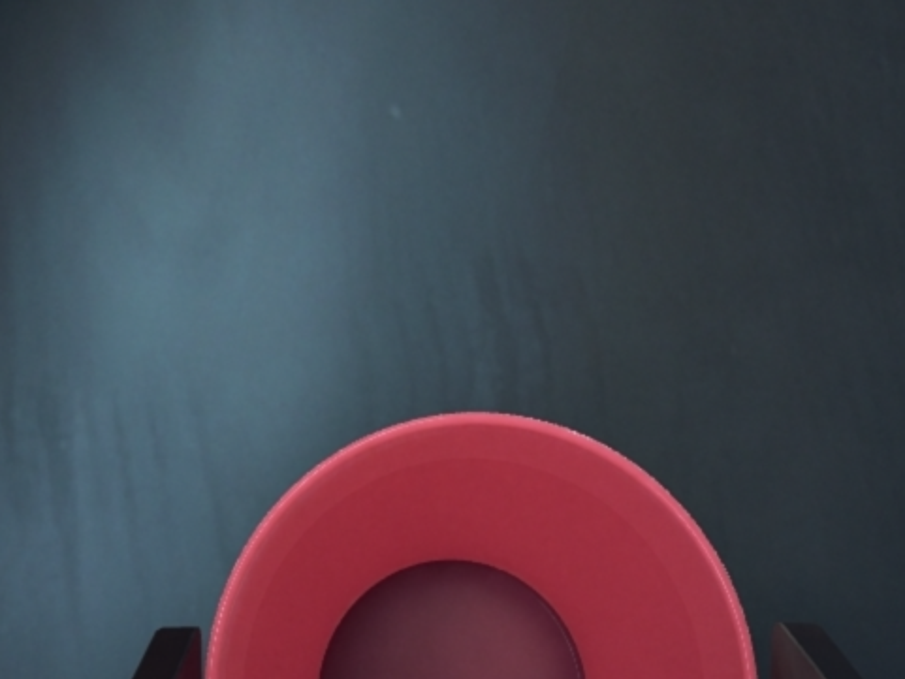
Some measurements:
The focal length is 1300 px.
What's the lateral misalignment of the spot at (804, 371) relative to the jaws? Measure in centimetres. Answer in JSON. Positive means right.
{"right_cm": 7.4}
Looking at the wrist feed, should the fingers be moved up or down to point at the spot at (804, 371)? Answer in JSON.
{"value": "up"}
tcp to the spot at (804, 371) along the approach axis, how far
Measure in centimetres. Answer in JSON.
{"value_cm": 7.8}
